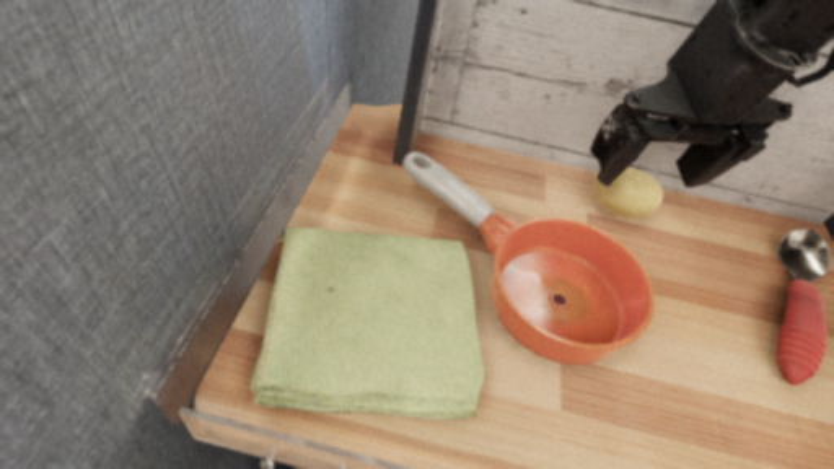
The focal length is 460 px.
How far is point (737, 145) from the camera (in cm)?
26.6
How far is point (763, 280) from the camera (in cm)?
30.1
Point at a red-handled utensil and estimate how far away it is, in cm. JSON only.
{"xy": [795, 357], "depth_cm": 25.0}
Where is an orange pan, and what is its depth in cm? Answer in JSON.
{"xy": [603, 298], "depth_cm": 27.0}
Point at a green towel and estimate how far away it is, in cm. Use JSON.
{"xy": [377, 308], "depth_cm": 23.4}
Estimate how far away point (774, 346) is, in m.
0.267
